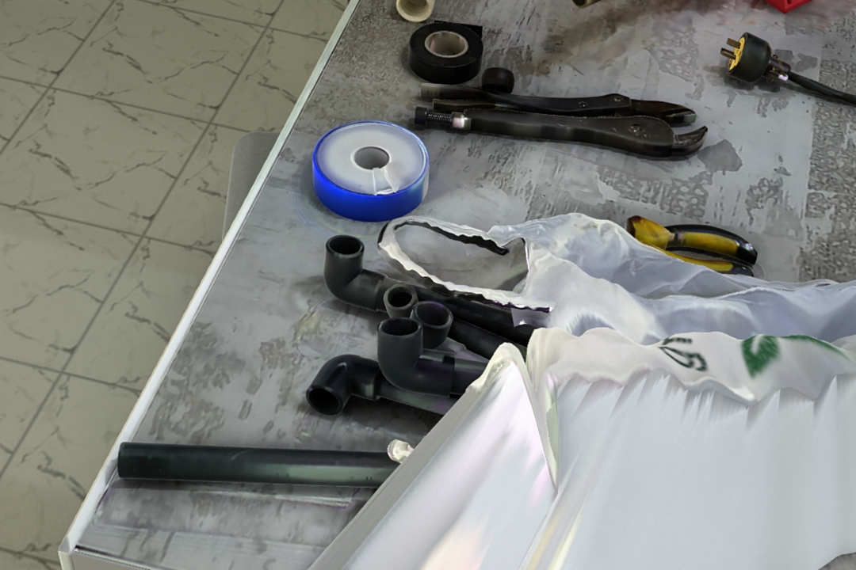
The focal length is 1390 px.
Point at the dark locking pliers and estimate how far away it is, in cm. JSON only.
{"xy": [567, 115], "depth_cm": 110.1}
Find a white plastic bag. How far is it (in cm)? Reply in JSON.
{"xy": [640, 474], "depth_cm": 77.5}
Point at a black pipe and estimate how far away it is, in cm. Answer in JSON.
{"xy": [445, 374], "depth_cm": 85.2}
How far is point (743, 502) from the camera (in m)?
0.796
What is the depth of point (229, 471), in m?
0.828
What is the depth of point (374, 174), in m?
1.008
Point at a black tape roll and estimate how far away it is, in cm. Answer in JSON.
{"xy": [422, 47], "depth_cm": 113.0}
